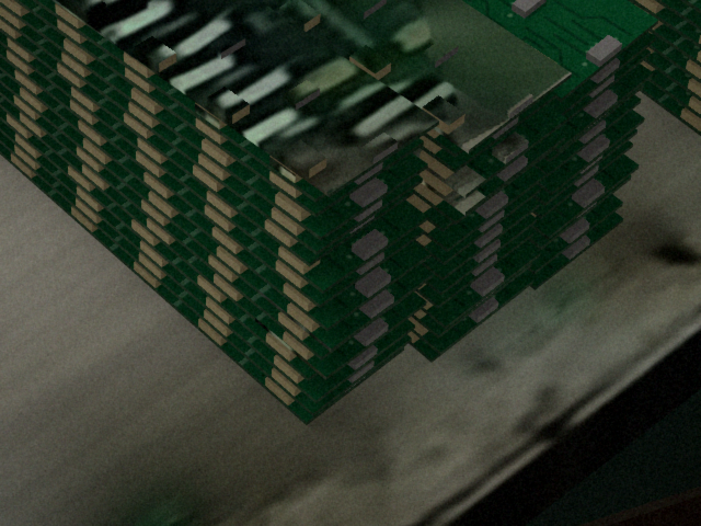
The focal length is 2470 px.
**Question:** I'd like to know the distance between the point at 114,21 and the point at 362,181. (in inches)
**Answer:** 2.6 inches

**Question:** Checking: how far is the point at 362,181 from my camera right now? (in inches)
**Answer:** 19.5 inches

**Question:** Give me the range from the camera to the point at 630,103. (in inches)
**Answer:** 21.8 inches

